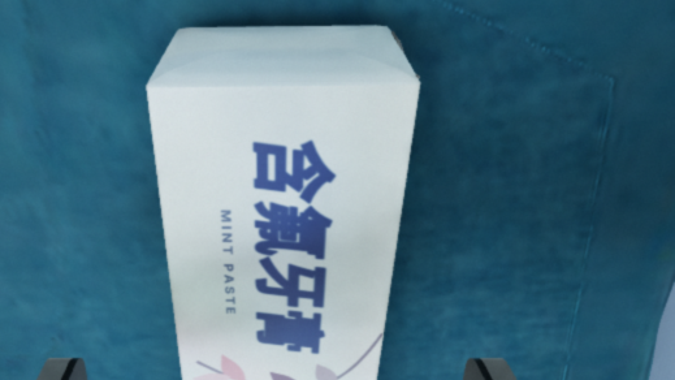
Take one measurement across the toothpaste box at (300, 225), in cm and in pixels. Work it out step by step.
Physical span ≈ 5.5 cm
Edges: (164, 225), (398, 225)
Span in the image = 398 - 164 = 234 px
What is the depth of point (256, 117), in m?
0.116
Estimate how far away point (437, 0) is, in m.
0.143
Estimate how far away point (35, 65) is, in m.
0.152
